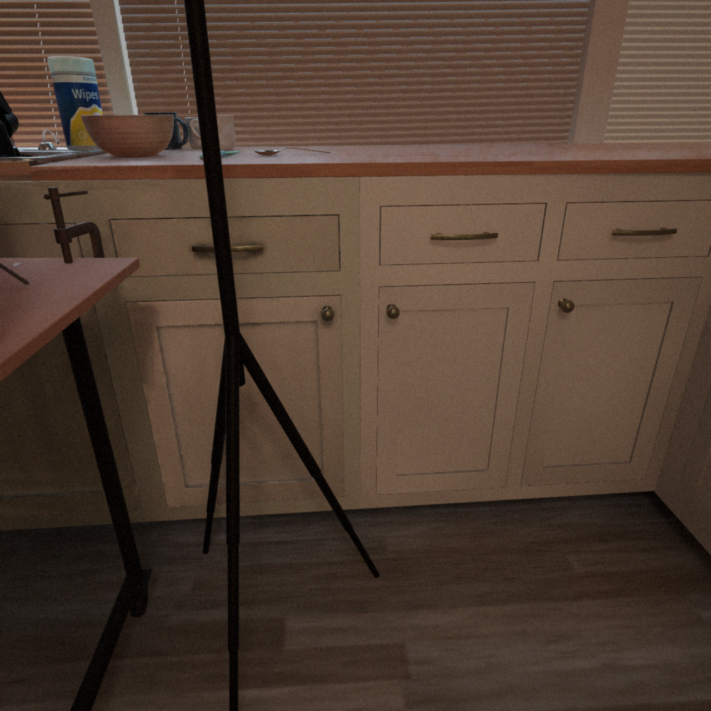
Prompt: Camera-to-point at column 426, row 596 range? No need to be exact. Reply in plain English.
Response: The point at column 426, row 596 sits 116 centimeters from the camera.

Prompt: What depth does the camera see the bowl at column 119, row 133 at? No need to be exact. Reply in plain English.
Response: Along the camera's viewing axis, the bowl at column 119, row 133 is 108 centimeters out.

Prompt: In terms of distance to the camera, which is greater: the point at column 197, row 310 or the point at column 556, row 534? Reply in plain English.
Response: From the camera's viewpoint, the farther of the point at column 197, row 310 and the point at column 556, row 534 is the point at column 556, row 534.

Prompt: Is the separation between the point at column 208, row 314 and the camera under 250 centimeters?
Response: yes

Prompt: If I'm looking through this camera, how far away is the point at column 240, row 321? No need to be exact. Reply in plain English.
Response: Looking through the camera, the point at column 240, row 321 is about 109 centimeters away.

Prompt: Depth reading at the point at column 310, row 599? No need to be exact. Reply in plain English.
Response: The point at column 310, row 599 has a depth from the camera of 116 centimeters.

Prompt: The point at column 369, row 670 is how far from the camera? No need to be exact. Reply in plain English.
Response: The point at column 369, row 670 lies at roughly 101 centimeters from the camera.

